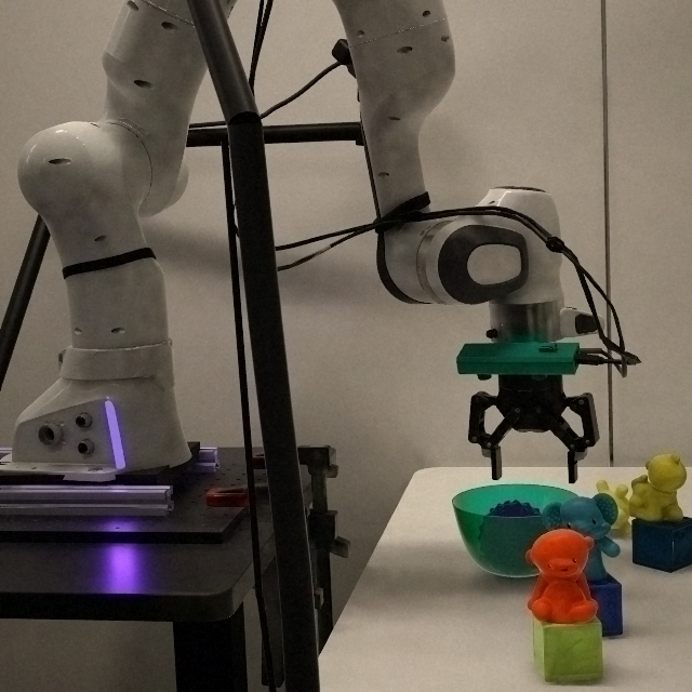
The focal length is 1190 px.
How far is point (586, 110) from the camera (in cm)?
185.2
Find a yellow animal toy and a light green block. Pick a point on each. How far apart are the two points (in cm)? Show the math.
Yellow animal toy: pixel (665, 479), depth ≈ 137.6 cm
Light green block: pixel (575, 641), depth ≈ 109.4 cm
Difference across the image ≈ 19.7 cm
Depth difference = 137.6 − 109.4 = 28.2 cm
Straight-line distance = √(difference across the image² + depth difference²) = √(19.7² + 28.2²) = 34.4 cm
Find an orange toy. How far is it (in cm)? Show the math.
Position in the image: (567, 603)
Edge pixels: (559, 529), (563, 623)
Apparent size = √((563 − 559)² + (623 − 529)²) = 94 px
Physical size ≈ 8.5 cm
Distance from the camera = focal length × physical size / apparent size = 1190 × 8.5 / 94 = 107.6 cm
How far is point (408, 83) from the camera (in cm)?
124.3
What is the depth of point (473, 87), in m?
1.879
